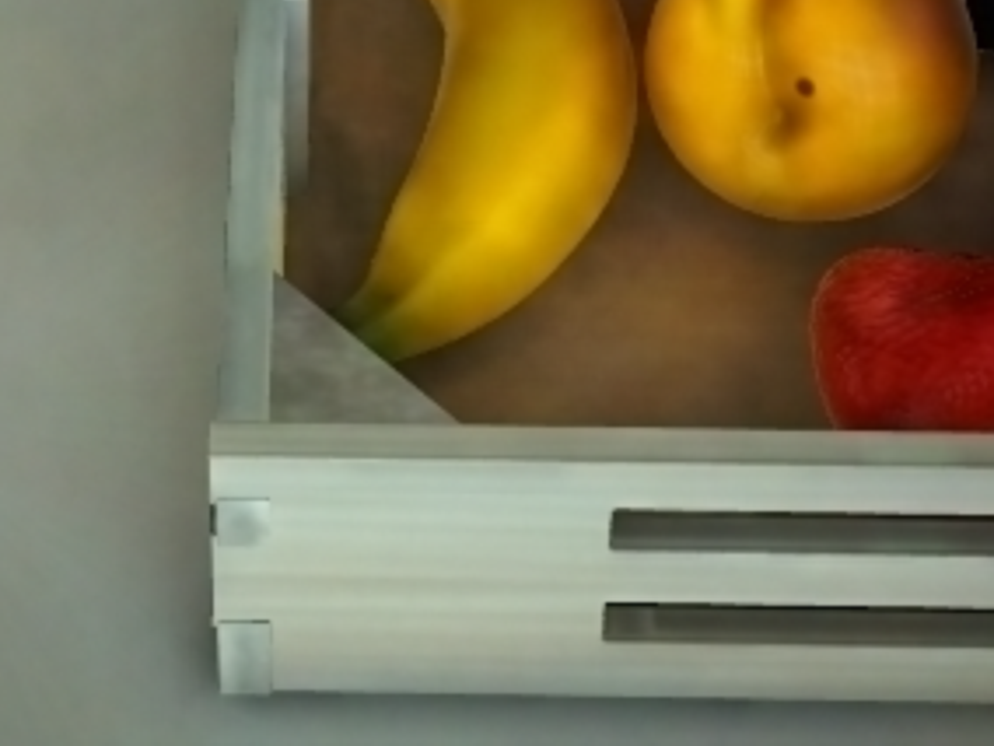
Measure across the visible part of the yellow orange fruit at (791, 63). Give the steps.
Physical span ≈ 6.2 cm
Opposite edges: (644, 63), (976, 63)
Span in the image = 976 - 644 = 332 px
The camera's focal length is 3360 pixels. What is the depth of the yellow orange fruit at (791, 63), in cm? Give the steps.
Depth = focal length * physical span / span in the image = 3360 * 6.2 / 332 = 62.7 cm
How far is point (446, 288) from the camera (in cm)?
60.8
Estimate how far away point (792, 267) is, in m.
0.643
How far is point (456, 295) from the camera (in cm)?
60.9
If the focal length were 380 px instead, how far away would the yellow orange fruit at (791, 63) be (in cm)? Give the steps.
Depth = focal length * physical span / span in the image = 380 * 6.2 / 332 = 7.1 cm
